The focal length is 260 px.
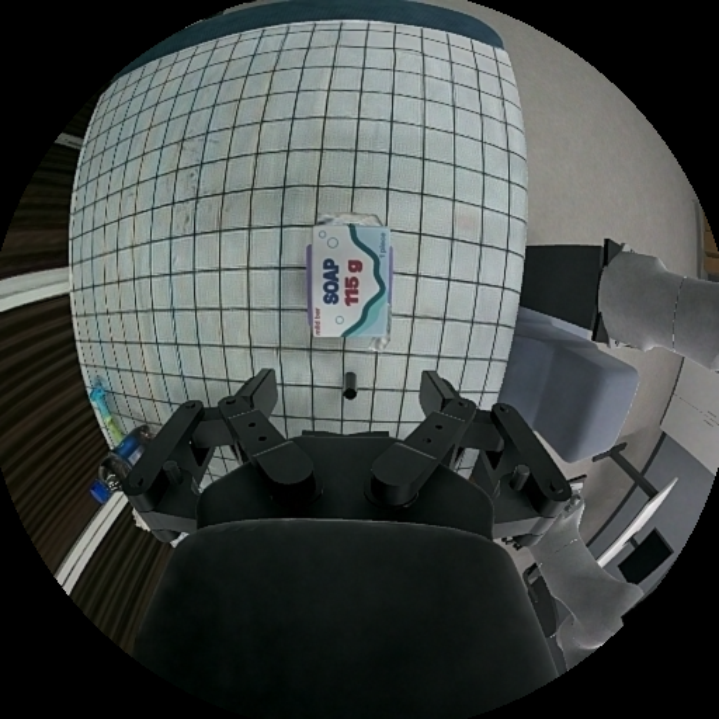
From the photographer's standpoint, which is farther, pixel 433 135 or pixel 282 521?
pixel 433 135

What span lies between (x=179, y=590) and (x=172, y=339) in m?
0.352

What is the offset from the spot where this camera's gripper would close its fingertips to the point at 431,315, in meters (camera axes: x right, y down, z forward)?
(0.089, -0.063, 0.129)

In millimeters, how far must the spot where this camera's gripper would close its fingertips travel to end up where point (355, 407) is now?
173

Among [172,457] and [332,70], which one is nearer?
[172,457]

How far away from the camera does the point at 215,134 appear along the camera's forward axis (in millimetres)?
192

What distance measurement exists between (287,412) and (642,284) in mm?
531

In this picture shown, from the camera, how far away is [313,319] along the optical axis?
17.9 centimetres

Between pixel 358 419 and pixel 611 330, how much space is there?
0.429 metres

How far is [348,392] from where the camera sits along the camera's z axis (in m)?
0.268

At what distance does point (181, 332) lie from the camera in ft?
0.911

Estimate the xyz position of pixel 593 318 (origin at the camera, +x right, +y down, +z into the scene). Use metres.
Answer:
(0.373, -0.066, 0.289)

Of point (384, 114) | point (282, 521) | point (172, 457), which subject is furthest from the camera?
point (384, 114)

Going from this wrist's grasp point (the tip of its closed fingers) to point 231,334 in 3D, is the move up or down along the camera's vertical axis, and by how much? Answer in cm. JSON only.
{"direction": "up", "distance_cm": 4.2}

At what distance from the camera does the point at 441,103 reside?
0.189 metres

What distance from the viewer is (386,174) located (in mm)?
227

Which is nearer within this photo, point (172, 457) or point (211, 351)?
point (172, 457)

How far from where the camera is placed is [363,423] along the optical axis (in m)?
0.329

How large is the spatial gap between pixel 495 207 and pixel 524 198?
0.051 metres

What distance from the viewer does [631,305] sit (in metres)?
0.214

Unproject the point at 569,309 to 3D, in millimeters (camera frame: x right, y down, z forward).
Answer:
(368, -87, 342)

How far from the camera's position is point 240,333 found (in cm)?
28.2

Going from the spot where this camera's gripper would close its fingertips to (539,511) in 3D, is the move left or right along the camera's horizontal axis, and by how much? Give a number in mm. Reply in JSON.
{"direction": "right", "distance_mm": 59}

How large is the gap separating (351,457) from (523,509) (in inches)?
2.21

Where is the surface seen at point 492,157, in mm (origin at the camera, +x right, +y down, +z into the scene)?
(160, -242, 215)

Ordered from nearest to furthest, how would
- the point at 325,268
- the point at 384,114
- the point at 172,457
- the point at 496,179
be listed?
the point at 172,457, the point at 325,268, the point at 384,114, the point at 496,179

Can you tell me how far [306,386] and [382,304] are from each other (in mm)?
170
